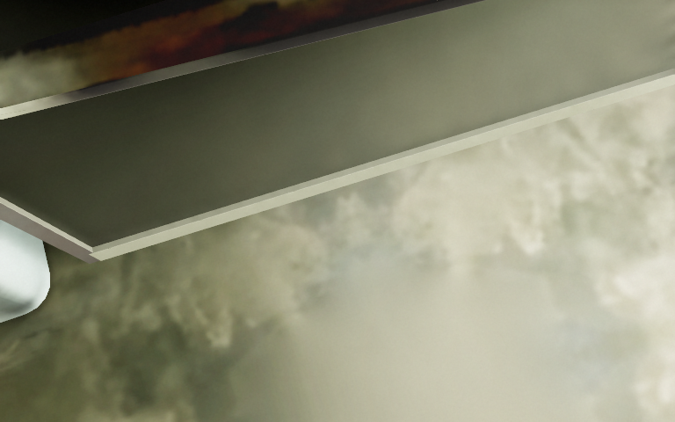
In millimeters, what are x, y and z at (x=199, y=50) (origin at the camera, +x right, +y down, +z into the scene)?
(-108, -126, 633)

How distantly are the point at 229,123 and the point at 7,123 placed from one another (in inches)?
9.29

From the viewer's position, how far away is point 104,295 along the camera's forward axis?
46.73 inches

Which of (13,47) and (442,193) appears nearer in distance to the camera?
(13,47)

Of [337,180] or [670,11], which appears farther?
[337,180]

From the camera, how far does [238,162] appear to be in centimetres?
101.3

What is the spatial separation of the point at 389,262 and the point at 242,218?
228 millimetres

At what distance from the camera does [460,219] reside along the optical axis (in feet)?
3.806

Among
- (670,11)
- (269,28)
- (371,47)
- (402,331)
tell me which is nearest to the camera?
(269,28)

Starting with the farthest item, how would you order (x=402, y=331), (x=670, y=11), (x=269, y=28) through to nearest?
(x=402, y=331) → (x=670, y=11) → (x=269, y=28)

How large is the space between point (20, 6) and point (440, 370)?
0.731 m

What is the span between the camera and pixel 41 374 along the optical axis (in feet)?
3.826

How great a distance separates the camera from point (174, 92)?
79.6 cm

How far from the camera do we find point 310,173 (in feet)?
3.696

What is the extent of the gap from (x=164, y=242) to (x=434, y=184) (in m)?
0.407

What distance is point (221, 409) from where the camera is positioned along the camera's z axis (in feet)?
3.693

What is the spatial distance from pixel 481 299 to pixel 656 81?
39.6 cm

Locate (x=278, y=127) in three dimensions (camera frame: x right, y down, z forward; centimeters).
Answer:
(-6.9, -9.8, 94.5)

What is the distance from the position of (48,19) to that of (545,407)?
79.1 centimetres

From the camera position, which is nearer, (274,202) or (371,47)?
(371,47)

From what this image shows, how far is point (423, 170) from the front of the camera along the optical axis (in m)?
1.186

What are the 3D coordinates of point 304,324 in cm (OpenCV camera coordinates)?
(-4.7, 16.1, 114.4)

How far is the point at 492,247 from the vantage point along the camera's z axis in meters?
1.145
